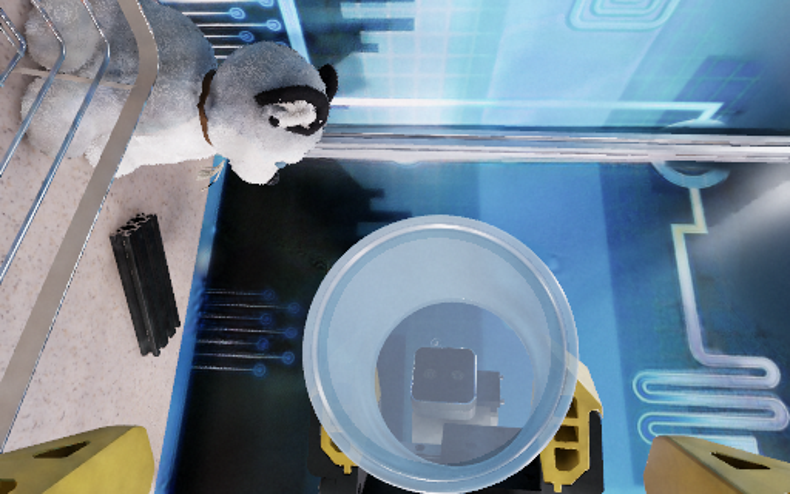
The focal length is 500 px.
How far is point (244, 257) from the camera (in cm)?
76.9
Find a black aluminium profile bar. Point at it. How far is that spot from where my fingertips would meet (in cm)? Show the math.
Where the fingertips would meet: pixel (396, 455), depth ~ 9.5 cm
Black aluminium profile bar: pixel (148, 321), depth ~ 53.6 cm
Ahead = object depth - fingertip depth = 53.6 - 9.5 = 44.1 cm
Right of the fingertips ~ -26.3 cm
Down from the fingertips ~ 4.0 cm
Straight-line distance = sqrt(ahead**2 + right**2 + down**2) = sqrt(44.1**2 + (-26.3)**2 + 4.0**2) = 51.5 cm
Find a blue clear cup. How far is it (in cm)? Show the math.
Pixel: (434, 338)
Edges: (302, 354), (578, 354)
Size in pixels = 578 - 302 = 276 px
True size ~ 6.4 cm
Depth = focal length * true size / size in pixels = 500 * 6.4 / 276 = 11.6 cm
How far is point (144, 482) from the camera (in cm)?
9.1
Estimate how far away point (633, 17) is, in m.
0.588
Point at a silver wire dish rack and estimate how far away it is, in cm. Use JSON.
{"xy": [88, 206], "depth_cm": 29.7}
